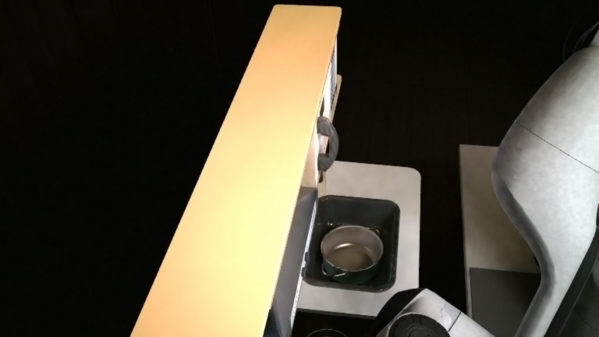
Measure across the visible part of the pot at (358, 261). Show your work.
Real size ≈ 11.5 cm
Opposite edges: (322, 254), (381, 254)
Apparent size = 381 - 322 = 59 px
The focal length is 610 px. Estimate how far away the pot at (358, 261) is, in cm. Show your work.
Distance = focal length · real size / apparent size = 610 · 11.5 / 59 = 118.9 cm
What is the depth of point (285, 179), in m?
0.736
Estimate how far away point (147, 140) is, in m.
2.241
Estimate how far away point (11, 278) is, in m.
1.615
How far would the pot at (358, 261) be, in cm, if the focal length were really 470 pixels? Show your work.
Distance = focal length · real size / apparent size = 470 · 11.5 / 59 = 91.6 cm
